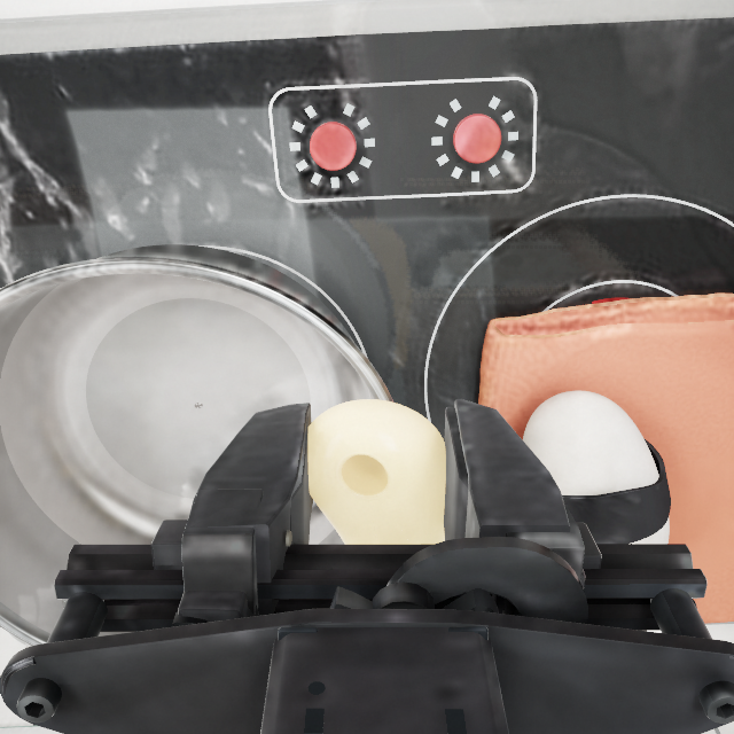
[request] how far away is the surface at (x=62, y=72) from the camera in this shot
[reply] ~0.209 m
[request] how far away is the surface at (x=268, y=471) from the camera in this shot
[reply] ~0.141 m
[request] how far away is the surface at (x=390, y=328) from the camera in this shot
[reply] ~0.237 m
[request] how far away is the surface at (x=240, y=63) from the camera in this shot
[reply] ~0.208 m
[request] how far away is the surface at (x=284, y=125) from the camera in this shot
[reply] ~0.214 m
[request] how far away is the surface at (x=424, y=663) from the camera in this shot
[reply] ~0.103 m
